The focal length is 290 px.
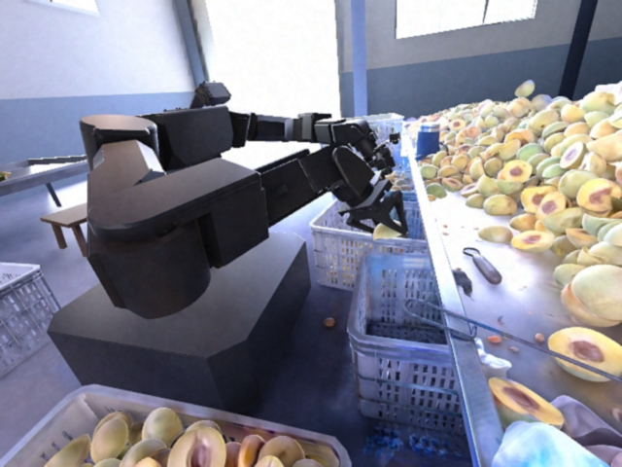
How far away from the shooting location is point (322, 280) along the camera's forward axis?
1202mm

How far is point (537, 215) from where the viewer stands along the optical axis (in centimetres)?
63.8

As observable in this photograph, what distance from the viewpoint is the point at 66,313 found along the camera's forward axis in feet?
2.650

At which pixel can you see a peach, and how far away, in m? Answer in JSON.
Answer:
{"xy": [499, 233], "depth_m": 0.626}

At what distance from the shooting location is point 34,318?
3.393 feet

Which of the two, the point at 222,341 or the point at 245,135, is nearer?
the point at 222,341

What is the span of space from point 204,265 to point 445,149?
1116mm

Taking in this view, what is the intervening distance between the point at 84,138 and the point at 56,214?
5.655ft

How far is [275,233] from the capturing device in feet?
3.738

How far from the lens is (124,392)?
523mm

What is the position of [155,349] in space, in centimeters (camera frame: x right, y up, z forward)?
(-35.1, -26.2, 65.2)

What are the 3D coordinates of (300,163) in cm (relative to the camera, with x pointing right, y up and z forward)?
(-1.6, 10.7, 44.4)

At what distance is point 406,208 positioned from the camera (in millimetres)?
1249

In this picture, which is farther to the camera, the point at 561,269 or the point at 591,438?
the point at 561,269

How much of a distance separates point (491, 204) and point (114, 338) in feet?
3.267

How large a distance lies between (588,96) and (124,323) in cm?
133.1

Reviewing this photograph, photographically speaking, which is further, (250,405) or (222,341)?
(250,405)

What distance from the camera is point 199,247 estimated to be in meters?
0.304
